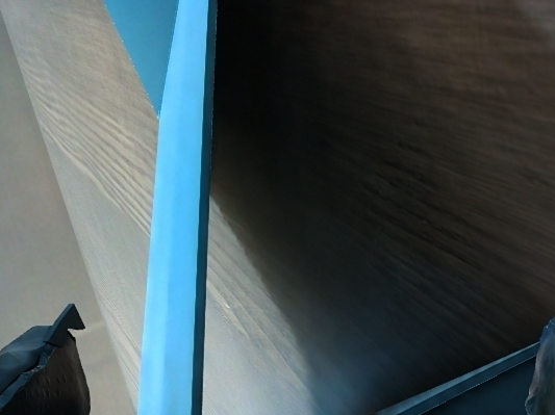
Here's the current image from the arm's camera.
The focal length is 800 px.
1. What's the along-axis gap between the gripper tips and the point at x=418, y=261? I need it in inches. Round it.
roughly 4 inches
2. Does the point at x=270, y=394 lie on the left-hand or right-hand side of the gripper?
left
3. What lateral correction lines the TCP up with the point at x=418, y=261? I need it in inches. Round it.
1 inch to the right
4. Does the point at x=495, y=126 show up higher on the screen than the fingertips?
yes
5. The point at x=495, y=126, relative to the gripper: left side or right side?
right
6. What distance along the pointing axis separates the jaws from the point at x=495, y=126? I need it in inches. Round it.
roughly 3 inches
